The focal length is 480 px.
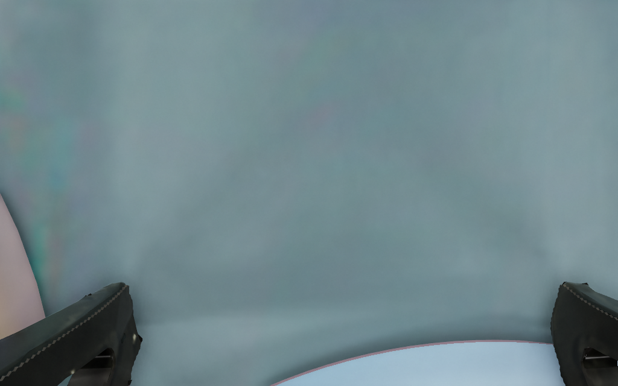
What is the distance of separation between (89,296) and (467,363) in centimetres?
7.9

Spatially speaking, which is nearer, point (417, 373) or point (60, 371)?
point (60, 371)

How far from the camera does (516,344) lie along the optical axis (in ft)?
0.352

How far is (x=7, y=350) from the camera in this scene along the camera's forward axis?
0.069 meters

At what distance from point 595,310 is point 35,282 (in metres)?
0.115

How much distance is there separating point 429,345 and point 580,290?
0.033 metres

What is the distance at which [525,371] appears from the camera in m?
0.102

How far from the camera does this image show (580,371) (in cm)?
9.3

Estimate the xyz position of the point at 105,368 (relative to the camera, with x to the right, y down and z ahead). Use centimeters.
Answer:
(-4.0, 3.4, 9.3)

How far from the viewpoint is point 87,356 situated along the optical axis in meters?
0.083

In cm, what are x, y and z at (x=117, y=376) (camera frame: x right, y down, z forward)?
(-3.8, 3.6, 9.4)

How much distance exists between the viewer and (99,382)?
92 mm

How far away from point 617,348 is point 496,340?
0.028m

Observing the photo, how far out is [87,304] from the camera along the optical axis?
0.089 meters

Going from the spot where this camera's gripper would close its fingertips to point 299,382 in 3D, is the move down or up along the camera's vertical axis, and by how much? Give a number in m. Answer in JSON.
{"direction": "down", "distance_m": 0.017}

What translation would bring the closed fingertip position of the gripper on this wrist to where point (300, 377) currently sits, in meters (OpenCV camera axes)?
(-0.010, 0.017, 0.003)

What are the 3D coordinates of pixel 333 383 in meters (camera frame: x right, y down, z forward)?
(0.005, 0.042, 0.104)

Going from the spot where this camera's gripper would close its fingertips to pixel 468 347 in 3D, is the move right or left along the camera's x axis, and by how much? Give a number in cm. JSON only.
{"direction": "right", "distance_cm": 2.8}

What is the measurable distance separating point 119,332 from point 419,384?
0.205 ft

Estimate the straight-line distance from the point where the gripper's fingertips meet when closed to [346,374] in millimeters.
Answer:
15

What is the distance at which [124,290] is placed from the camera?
0.099 m

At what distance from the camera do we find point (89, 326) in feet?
0.273

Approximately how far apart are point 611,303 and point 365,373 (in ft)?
0.165

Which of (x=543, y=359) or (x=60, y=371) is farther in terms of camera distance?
(x=543, y=359)
